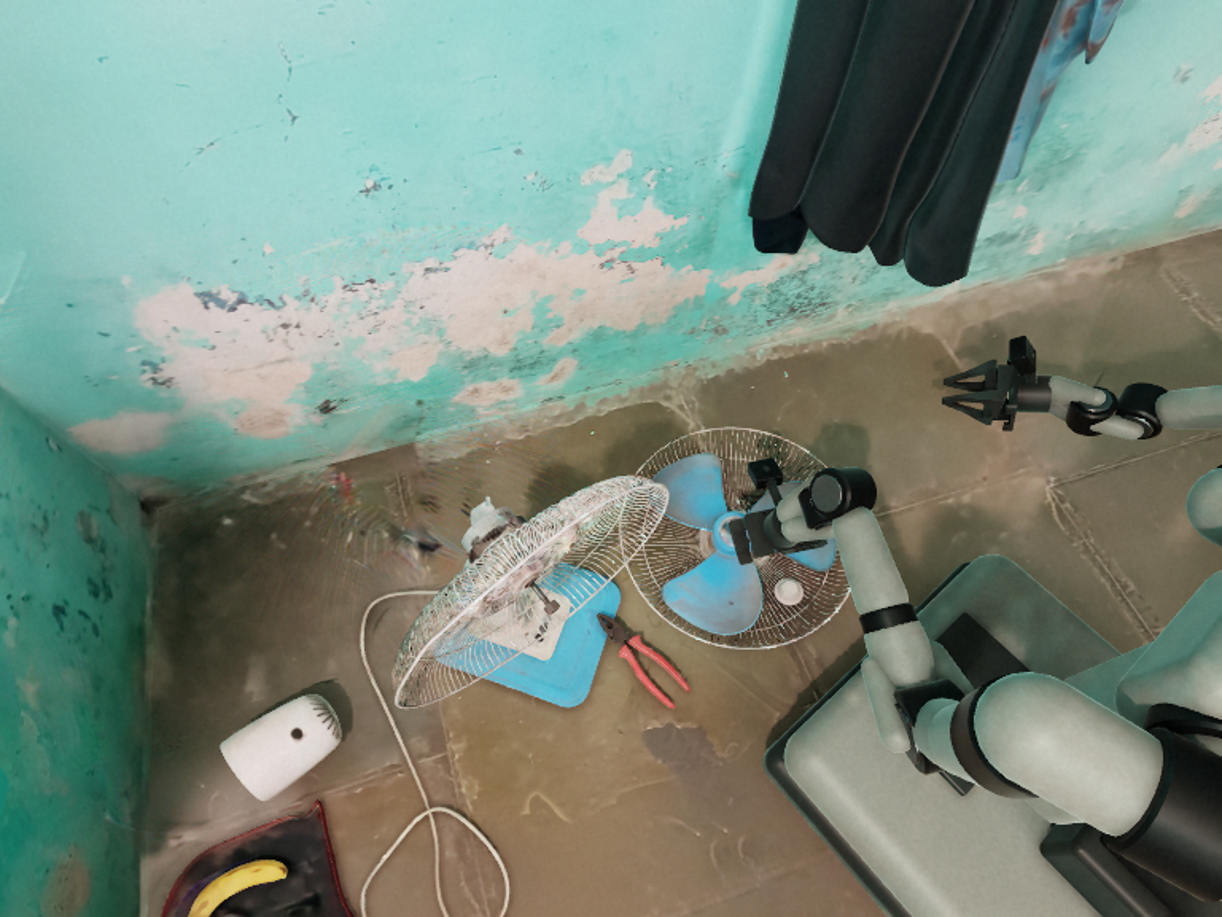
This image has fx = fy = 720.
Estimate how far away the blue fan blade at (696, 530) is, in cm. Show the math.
Actual size ≈ 33.4 cm
Opposite edges: (679, 460), (722, 635)
Apparent size = √((722 - 679)² + (635 - 460)²) = 180 px
Distance from the camera = focal length · actual size / apparent size = 720 · 33.4 / 180 = 133.6 cm
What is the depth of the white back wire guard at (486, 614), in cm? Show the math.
Actual size ≈ 40.0 cm
Opposite edges: (394, 689), (653, 481)
Apparent size = √((653 - 394)² + (689 - 481)²) = 332 px
Distance from the camera = focal length · actual size / apparent size = 720 · 40.0 / 332 = 86.7 cm
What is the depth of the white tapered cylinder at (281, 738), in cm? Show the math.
Actual size ≈ 10.4 cm
Opposite edges: (266, 714), (305, 773)
Apparent size = √((305 - 266)² + (773 - 714)²) = 71 px
Distance from the camera = focal length · actual size / apparent size = 720 · 10.4 / 71 = 105.5 cm
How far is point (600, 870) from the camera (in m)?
1.05
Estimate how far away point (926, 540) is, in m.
1.30
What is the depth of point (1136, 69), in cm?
116.4
